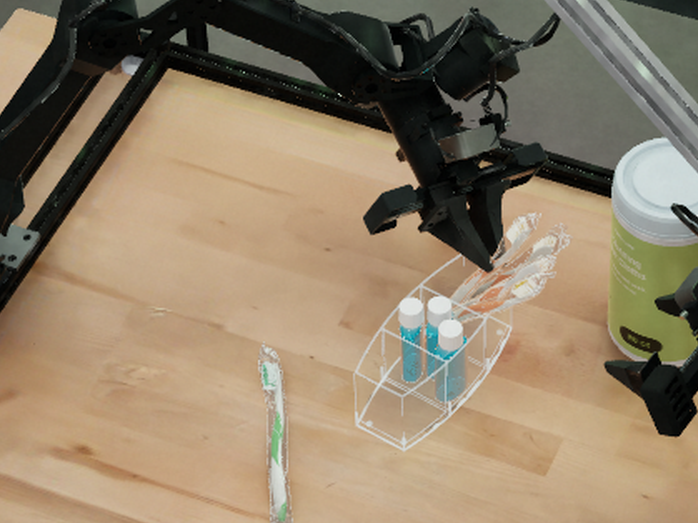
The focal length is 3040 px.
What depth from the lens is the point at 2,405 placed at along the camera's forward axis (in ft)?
9.355

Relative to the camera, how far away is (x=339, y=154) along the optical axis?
305.4 cm

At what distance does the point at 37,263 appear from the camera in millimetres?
2970

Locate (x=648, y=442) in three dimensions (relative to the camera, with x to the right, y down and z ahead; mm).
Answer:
(275, 166, 2793)

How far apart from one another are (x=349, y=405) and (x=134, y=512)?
0.749 feet

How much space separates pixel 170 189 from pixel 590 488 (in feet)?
1.823

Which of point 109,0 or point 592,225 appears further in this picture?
point 592,225

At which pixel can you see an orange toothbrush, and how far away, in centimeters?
(513, 293), 274.0 centimeters

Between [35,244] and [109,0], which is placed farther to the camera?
[35,244]

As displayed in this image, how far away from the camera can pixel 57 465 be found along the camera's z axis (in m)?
2.801

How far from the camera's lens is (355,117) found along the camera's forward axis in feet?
10.107

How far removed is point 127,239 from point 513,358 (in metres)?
0.409

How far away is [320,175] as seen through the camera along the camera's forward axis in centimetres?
303.5

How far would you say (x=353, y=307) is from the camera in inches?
114.83

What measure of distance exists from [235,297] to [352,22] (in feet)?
1.045

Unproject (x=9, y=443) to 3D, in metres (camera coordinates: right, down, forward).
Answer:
(-0.315, 0.169, 2.820)

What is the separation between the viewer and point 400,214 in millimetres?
2769
